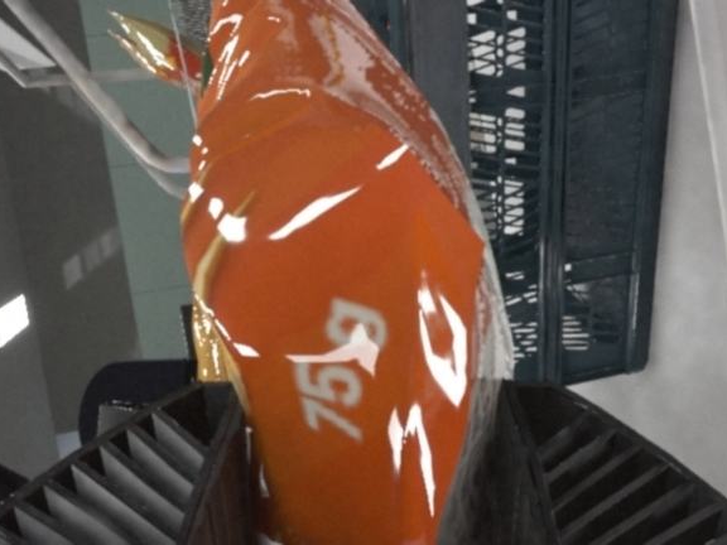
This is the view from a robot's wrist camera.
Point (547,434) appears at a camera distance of 122 millimeters.
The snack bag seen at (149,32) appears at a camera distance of 1361 millimeters.
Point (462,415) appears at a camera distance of 71 millimeters.
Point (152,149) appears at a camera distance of 1303 millimeters.
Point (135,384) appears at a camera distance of 618 millimeters.
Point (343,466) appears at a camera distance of 94 millimeters.
